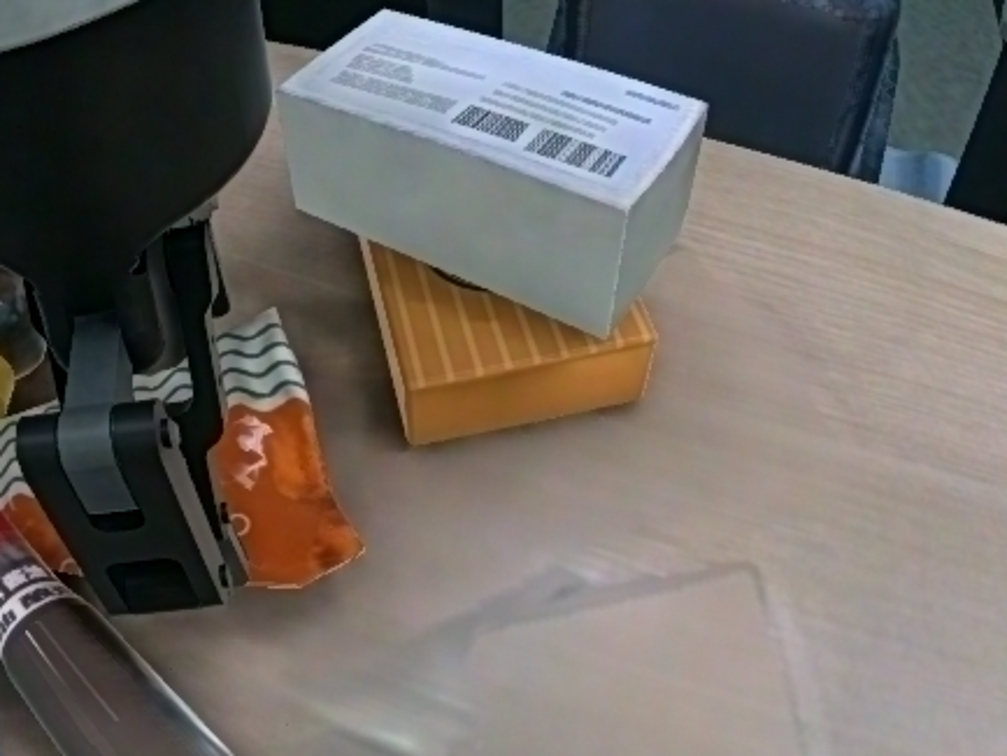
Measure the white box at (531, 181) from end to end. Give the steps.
Actual size ~ 13.8 cm
Endpoints: (277, 100), (681, 229)
Size in the image = sqrt((681 - 277)**2 + (229 - 100)**2) = 424 px
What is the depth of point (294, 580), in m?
0.234
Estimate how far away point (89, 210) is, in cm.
14.1
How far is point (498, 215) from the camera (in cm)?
27.0
